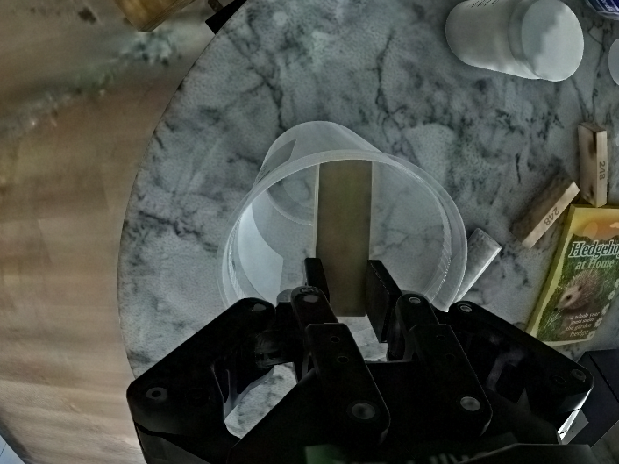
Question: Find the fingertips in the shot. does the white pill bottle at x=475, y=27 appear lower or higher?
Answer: higher

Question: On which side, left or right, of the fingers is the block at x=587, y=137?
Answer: right

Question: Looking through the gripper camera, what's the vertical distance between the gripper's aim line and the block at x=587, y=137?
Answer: up 8 cm

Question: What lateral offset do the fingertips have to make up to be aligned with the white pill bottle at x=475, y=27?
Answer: right 9 cm

